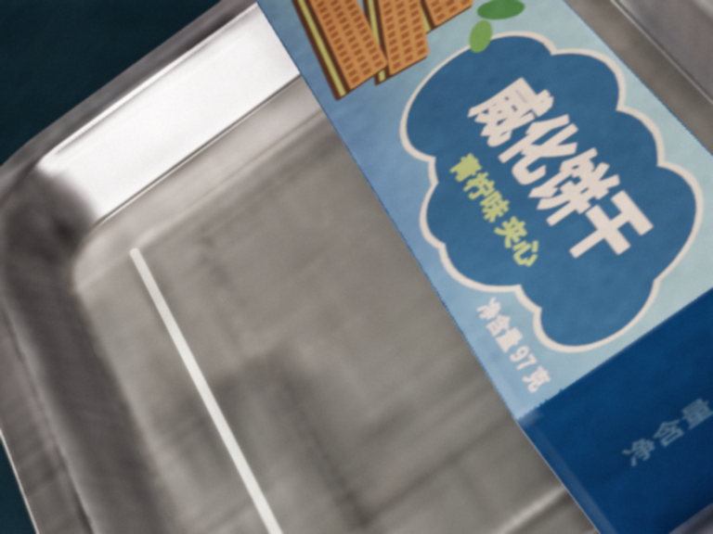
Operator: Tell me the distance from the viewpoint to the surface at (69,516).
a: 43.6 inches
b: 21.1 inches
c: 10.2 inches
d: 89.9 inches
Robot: b
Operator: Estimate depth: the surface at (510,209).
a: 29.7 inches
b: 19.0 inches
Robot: b
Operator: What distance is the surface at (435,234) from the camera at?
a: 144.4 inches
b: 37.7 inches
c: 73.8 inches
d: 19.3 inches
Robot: d
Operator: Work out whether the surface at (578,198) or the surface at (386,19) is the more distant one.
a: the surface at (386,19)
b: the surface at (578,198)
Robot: a
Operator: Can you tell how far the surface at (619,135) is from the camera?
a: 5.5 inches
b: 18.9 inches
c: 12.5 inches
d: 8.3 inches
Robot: b
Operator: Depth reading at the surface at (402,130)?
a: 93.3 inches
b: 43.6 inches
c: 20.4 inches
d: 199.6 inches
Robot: c
